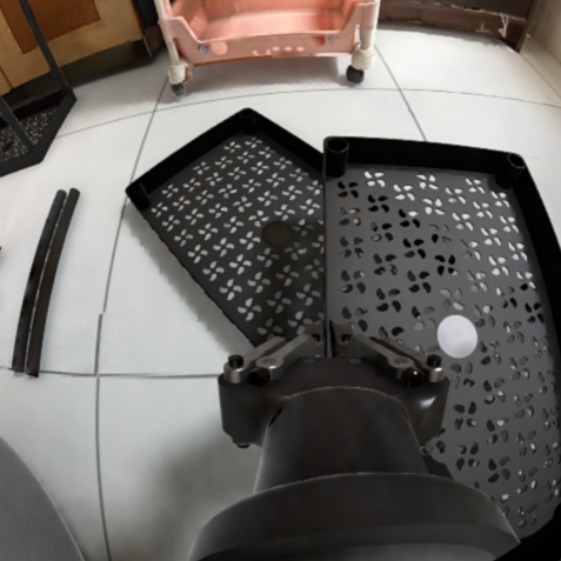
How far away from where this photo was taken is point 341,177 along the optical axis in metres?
0.306

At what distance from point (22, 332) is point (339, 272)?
1.324 ft

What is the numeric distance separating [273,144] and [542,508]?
526 millimetres

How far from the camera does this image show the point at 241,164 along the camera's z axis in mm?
433

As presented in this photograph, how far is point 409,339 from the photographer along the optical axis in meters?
0.235

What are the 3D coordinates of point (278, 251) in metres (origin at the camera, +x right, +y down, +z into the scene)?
(-0.003, -0.033, 0.372)

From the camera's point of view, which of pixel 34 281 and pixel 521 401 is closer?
pixel 521 401

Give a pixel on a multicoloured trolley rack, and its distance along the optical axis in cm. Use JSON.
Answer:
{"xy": [313, 14], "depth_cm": 52.2}

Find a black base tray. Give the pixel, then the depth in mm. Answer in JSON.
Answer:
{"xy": [41, 147], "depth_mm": 493}

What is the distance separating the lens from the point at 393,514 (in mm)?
36

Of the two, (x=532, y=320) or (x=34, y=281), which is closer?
(x=532, y=320)

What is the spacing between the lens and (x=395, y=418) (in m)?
0.082

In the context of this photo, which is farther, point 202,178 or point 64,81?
point 64,81

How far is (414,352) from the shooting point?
130 millimetres

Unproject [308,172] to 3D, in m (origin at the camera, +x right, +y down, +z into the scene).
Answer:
(0.036, -0.142, 0.417)

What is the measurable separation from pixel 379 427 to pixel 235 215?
353 mm

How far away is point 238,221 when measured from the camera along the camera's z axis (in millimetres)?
395

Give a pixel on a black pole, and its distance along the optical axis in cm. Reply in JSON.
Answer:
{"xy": [34, 331], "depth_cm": 33.7}

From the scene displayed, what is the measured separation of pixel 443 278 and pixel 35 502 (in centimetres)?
42.8

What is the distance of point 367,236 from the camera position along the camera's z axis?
0.275 metres
